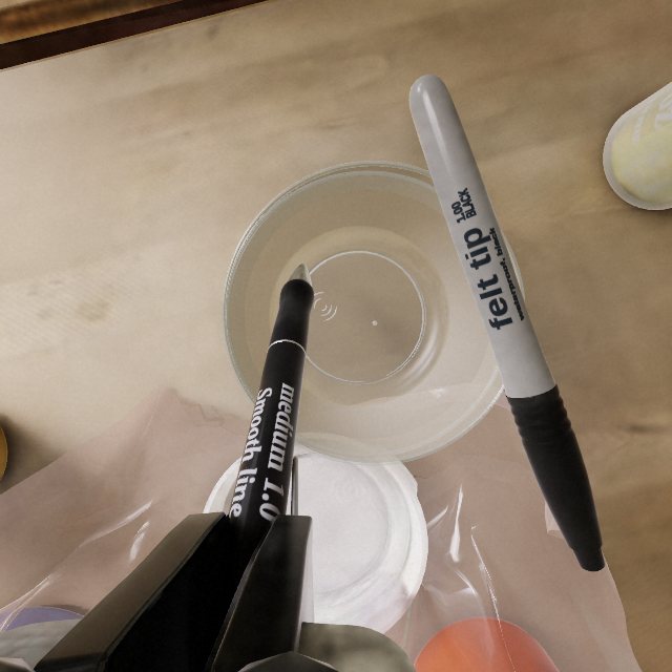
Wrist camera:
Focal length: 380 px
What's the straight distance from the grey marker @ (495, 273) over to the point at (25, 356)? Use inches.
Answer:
Approximately 7.9 inches.
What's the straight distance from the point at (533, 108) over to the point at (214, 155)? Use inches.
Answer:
Approximately 5.8 inches.
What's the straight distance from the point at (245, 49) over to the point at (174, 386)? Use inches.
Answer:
Approximately 6.1 inches.
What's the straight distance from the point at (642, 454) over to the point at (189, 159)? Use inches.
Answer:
Approximately 9.9 inches.
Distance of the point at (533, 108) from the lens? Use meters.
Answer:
Maybe 0.174 meters.
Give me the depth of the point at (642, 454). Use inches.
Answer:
It's 7.1 inches away.
